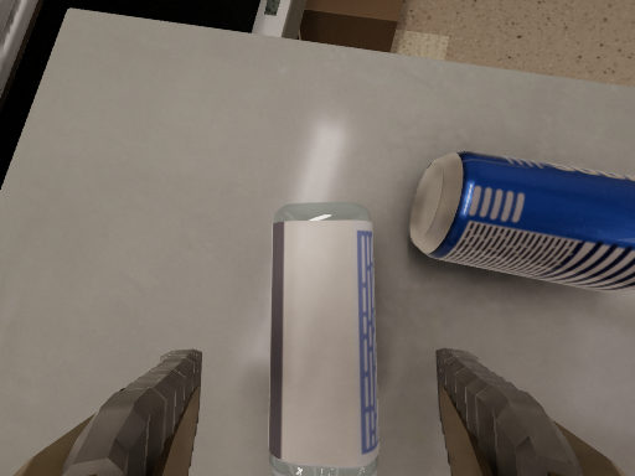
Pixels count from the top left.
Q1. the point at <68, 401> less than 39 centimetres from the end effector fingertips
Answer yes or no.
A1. yes

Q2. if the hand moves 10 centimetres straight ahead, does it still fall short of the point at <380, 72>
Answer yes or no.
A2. no

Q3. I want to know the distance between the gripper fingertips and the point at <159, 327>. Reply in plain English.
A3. Approximately 14.0 centimetres.

